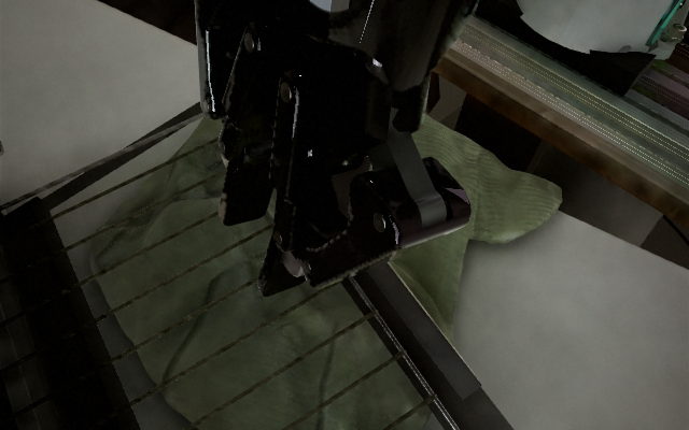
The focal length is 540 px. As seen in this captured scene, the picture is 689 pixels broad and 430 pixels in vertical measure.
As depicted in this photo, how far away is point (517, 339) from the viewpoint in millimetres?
351

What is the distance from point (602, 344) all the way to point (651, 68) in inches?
13.11

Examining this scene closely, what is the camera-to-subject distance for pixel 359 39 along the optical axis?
12.3 centimetres

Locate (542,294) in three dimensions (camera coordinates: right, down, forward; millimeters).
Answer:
(138, 55, 374)

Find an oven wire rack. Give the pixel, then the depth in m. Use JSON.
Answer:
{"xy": [348, 388], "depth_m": 0.243}

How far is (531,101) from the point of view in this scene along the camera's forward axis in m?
0.54

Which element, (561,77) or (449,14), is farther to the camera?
(561,77)

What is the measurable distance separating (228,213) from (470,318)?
7.64 inches

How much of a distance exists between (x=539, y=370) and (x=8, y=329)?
304 mm

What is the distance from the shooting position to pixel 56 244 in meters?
0.32

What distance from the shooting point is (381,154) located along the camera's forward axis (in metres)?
0.15

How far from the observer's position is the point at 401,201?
0.14 metres

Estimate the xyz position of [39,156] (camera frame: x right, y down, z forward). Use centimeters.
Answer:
(-22.6, -4.3, 39.8)

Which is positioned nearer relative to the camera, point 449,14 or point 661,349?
point 449,14

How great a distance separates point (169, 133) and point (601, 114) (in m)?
0.40

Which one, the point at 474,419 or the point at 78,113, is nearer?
the point at 474,419

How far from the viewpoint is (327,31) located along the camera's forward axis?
122 millimetres

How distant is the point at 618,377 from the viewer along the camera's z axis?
34.3 cm
